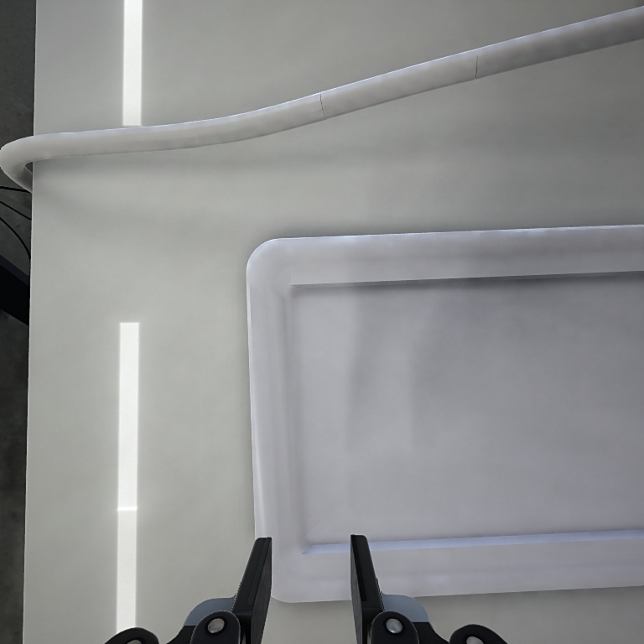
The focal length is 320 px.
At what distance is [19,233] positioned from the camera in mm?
1111

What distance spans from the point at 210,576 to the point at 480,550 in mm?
158

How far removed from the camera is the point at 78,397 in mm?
193

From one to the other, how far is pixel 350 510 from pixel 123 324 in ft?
0.575

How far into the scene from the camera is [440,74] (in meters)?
0.130

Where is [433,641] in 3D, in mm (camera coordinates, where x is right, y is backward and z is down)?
(29, -82, 83)

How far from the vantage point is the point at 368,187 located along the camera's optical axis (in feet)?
0.649

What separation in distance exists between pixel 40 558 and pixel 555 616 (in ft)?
1.020

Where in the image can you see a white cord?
[121,140]

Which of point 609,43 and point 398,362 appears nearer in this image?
point 609,43

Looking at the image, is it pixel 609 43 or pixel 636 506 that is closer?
pixel 609 43

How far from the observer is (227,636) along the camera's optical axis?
79mm

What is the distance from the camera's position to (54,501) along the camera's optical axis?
0.191 m

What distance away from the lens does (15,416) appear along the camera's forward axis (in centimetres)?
109.3

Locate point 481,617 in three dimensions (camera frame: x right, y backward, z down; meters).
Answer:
(0.096, -0.191, 0.178)

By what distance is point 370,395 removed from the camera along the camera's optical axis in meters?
0.186

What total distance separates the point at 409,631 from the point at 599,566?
177 mm
